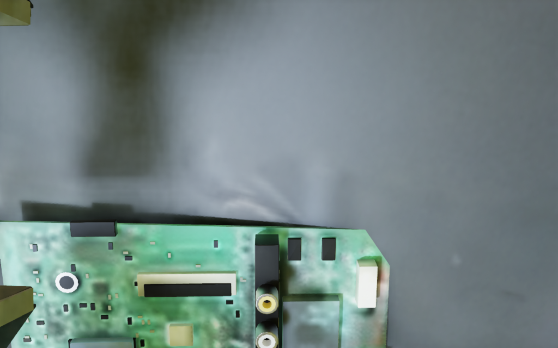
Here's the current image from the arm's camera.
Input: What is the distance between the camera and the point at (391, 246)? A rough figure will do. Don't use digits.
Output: twenty-one centimetres
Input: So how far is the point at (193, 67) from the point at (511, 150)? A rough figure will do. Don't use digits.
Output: twelve centimetres
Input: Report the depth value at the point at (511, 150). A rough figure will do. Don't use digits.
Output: nineteen centimetres
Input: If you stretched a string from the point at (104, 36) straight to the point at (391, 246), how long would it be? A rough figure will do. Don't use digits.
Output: thirteen centimetres
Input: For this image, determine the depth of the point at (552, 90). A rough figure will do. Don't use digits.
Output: nineteen centimetres
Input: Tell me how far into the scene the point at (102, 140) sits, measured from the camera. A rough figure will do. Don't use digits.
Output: twenty-one centimetres
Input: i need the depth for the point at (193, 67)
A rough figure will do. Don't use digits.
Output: twenty centimetres
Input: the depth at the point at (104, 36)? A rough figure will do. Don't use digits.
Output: twenty centimetres
